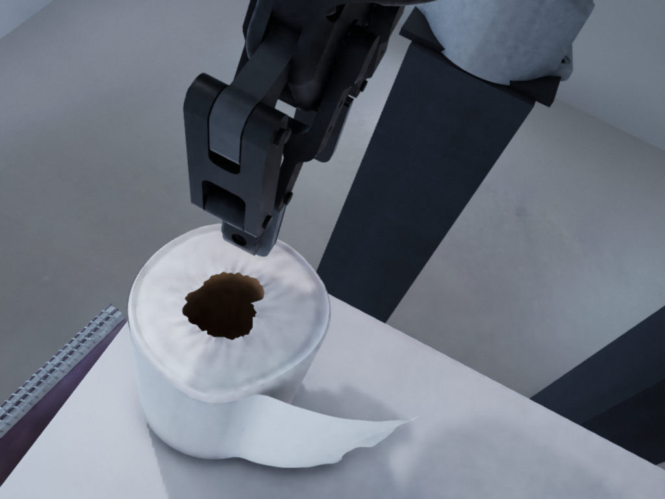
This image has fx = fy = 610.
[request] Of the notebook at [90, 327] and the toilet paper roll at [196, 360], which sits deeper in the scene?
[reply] notebook
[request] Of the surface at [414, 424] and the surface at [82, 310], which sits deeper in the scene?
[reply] surface at [82, 310]
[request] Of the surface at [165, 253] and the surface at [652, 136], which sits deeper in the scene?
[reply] surface at [652, 136]
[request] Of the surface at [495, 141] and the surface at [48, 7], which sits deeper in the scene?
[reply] surface at [48, 7]
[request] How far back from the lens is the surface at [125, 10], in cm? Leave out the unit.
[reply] 166.3
